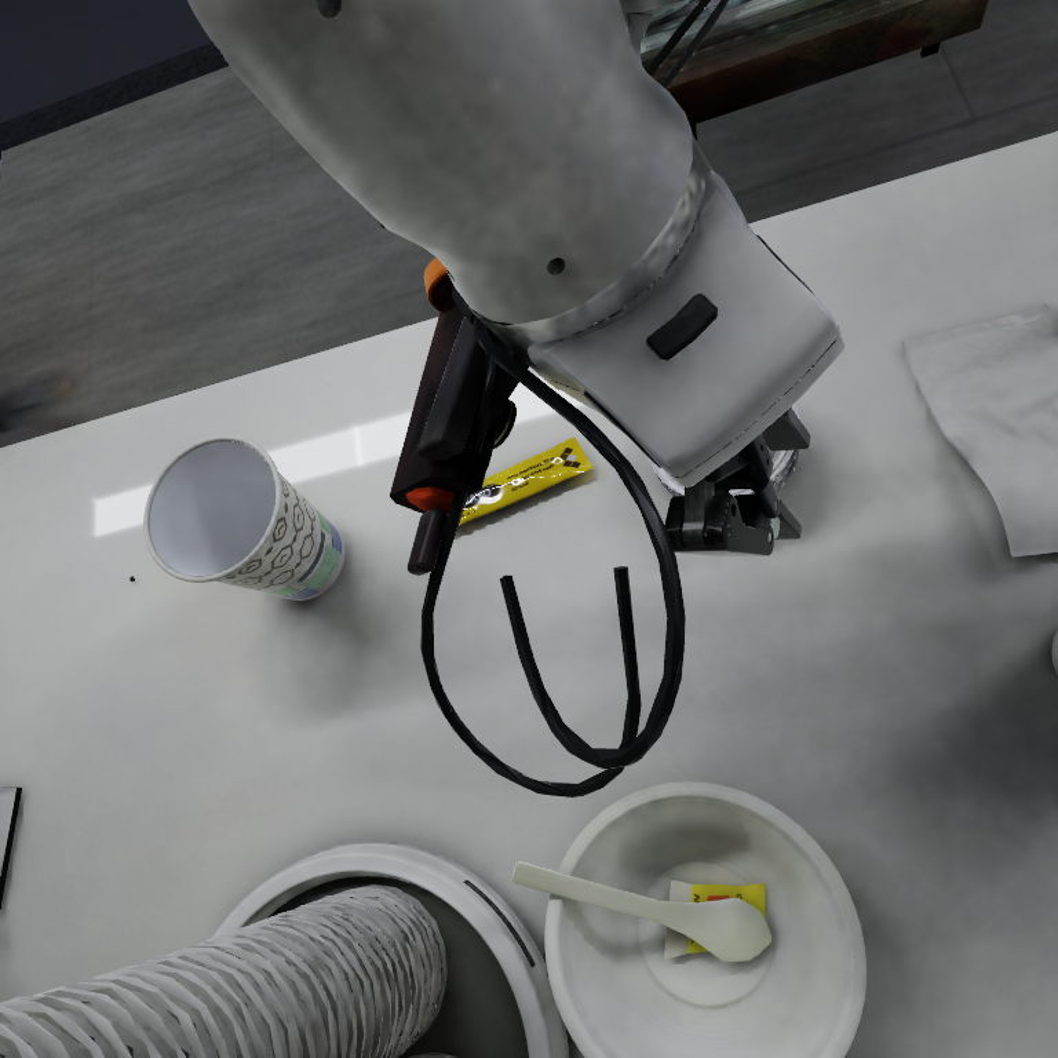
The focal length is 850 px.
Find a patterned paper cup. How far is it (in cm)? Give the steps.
Pixel: (284, 546)
Endpoints: (147, 497), (338, 530)
Apparent size = √((338 − 147)² + (530 − 497)²) = 194 px
True size ≈ 12.3 cm
Depth = focal length × true size ÷ apparent size = 850 × 12.3 ÷ 194 = 53.9 cm
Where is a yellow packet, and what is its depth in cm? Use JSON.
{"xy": [558, 460], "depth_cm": 56.6}
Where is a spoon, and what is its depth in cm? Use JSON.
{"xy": [732, 933], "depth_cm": 44.7}
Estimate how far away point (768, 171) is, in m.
1.585
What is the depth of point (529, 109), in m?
0.199
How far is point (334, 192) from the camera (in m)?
1.843
